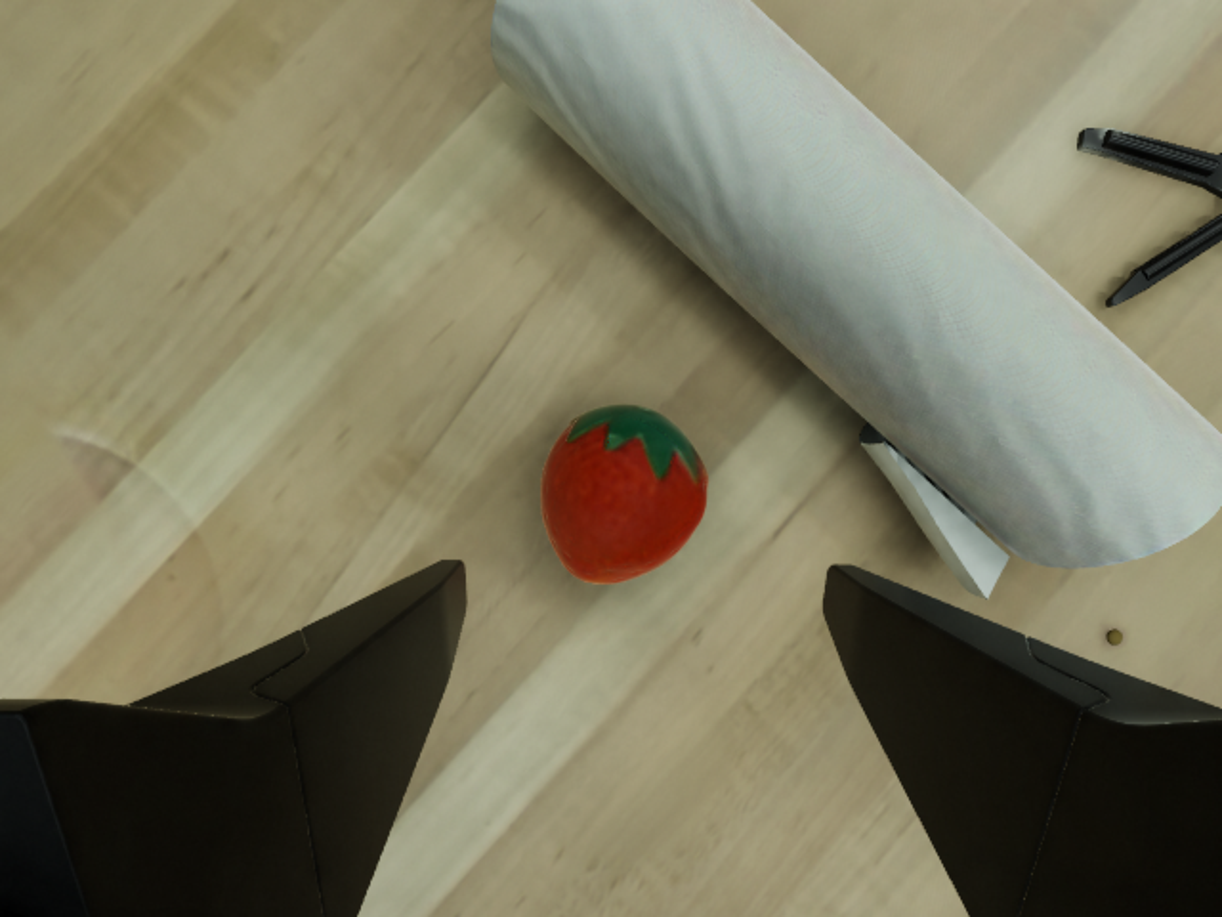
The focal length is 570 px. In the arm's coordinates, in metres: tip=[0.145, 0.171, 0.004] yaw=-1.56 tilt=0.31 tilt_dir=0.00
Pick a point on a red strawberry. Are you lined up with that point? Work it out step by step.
Red strawberry: pixel (619, 520)
Going straight down, the gripper lands at: (634, 561)
Gap right in the image ≈ -0.004 m
Gap up in the image ≈ 0.010 m
Image right, in the arm's axes = (cos(yaw), sin(yaw)) = (cos(-1.56), sin(-1.56)) = (0.011, -1.000)
Image up, in the arm's axes = (-sin(yaw), cos(yaw)) = (1.000, 0.011)
Move = gap right · image right + gap up · image up = -0.004 · (0.011, -1.000) + 0.010 · (1.000, 0.011) = (0.010, 0.004) m
Target = tip + move = (0.145, 0.171) + (0.010, 0.004) = (0.155, 0.175) m
Length of the move = √(0.010² + 0.004²) = 0.011 m
Lined up (within 0.02 m)? 0.011 < 0.02, so yes
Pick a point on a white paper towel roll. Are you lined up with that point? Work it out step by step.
White paper towel roll: pixel (1125, 470)
Going straight down, the gripper lands at: (634, 561)
Gap right in the image ≈ 0.106 m
Gap up in the image ≈ 0.024 m
Image right, in the arm's axes = (cos(yaw), sin(yaw)) = (cos(-1.56), sin(-1.56)) = (0.011, -1.000)
Image up, in the arm's axes = (-sin(yaw), cos(yaw)) = (1.000, 0.011)
Move = gap right · image right + gap up · image up = 0.106 · (0.011, -1.000) + 0.024 · (1.000, 0.011) = (0.025, -0.106) m
Target = tip + move = (0.145, 0.171) + (0.025, -0.106) = (0.170, 0.065) m
Length of the move = √(0.025² + (-0.106)²) = 0.109 m
Lined up (within 0.02 m)? 0.109 ≥ 0.02, so no
